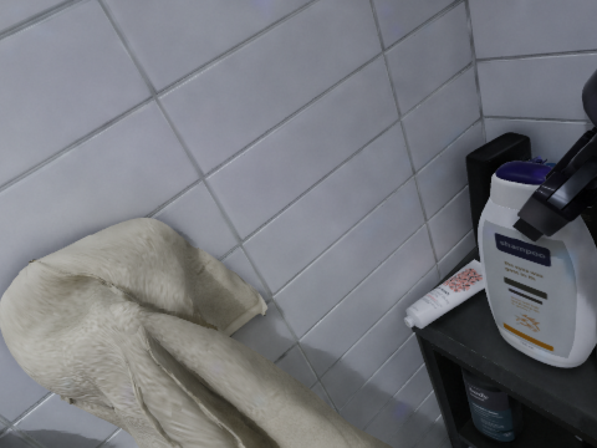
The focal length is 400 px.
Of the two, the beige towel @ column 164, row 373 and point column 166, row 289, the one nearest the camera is the beige towel @ column 164, row 373.
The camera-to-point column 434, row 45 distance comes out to 446 mm.
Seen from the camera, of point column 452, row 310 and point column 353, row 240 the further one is point column 452, row 310.
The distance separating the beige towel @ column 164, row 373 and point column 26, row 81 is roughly 202 mm.
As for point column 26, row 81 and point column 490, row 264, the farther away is point column 490, row 264.
